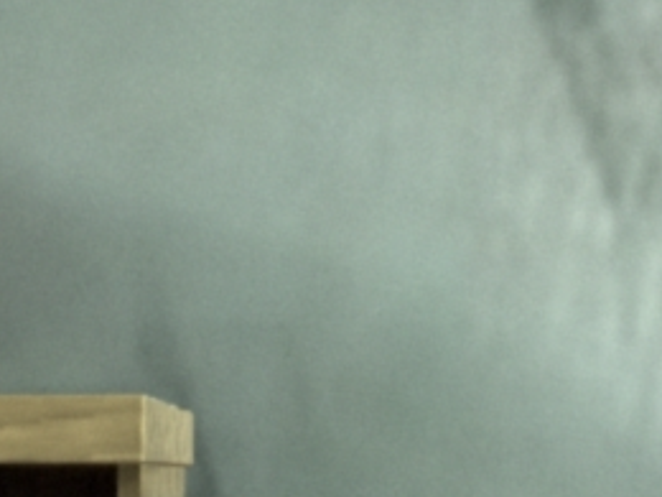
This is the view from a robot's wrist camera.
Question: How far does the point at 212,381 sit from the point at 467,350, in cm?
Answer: Straight line: 3.9 centimetres.

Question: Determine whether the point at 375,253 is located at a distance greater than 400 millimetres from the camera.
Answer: no

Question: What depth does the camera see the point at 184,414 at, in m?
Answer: Somewhere near 0.210 metres.

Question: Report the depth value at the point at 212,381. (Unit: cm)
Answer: Somewhere near 25.9 centimetres.

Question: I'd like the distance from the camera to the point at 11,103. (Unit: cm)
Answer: The depth is 26.6 centimetres.

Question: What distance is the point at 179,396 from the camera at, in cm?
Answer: The depth is 25.9 centimetres.

